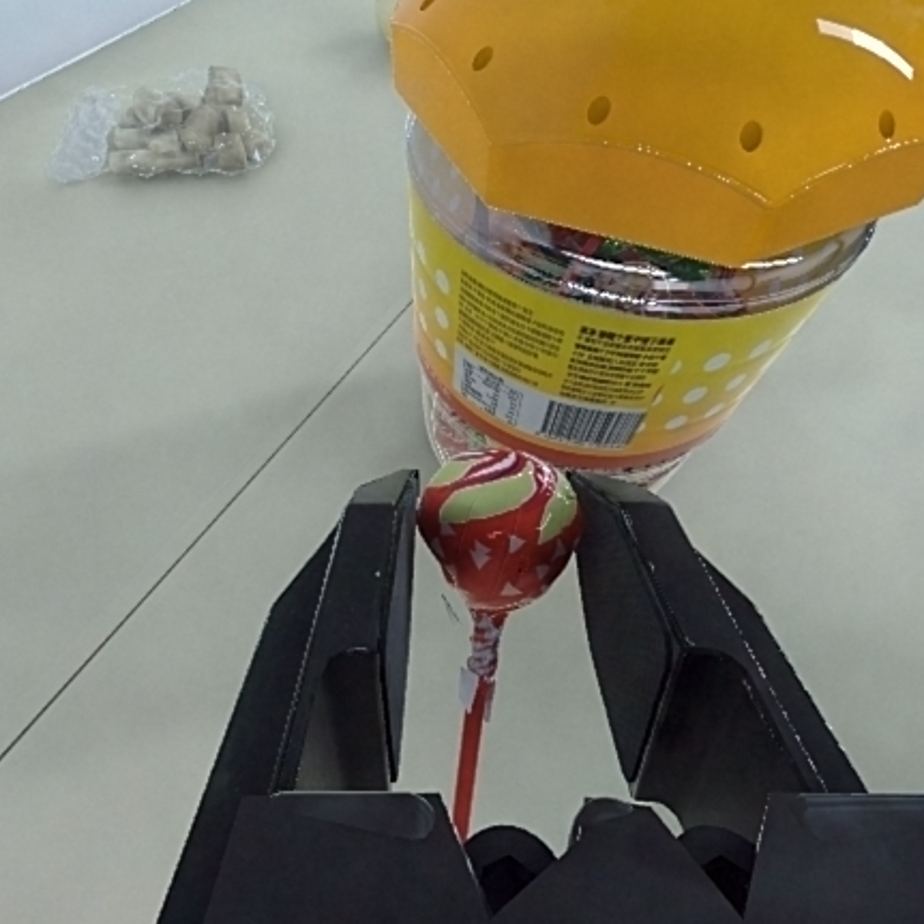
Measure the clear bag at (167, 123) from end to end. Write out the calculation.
True size ≈ 16.3 cm
Opposite edges: (60, 129), (274, 118)
Size in the image = √((274 - 60)² + (129 - 118)²) = 214 px
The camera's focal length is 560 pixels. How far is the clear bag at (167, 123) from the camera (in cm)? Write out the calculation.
Distance from the camera = focal length · true size / size in the image = 560 · 16.3 / 214 = 42.7 cm
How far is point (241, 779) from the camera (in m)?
0.051
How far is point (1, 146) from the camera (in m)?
0.427
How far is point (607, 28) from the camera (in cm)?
11.0
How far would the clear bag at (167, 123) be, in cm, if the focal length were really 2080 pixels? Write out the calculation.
Distance from the camera = focal length · true size / size in the image = 2080 · 16.3 / 214 = 158.4 cm
